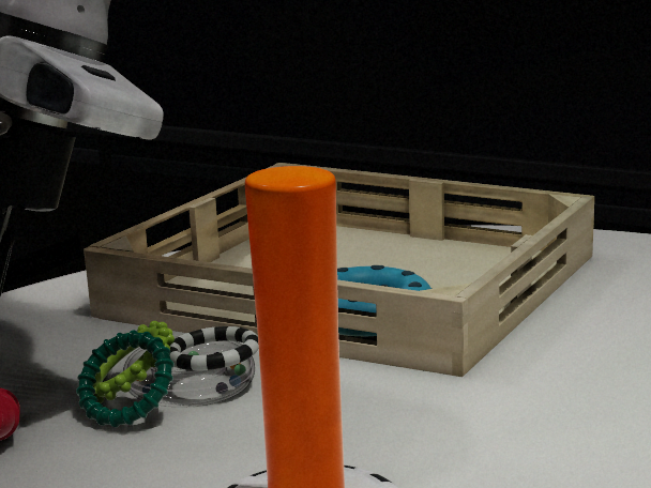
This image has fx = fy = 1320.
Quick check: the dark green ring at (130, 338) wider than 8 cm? nope
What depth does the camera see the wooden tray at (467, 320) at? approx. 86.5 cm
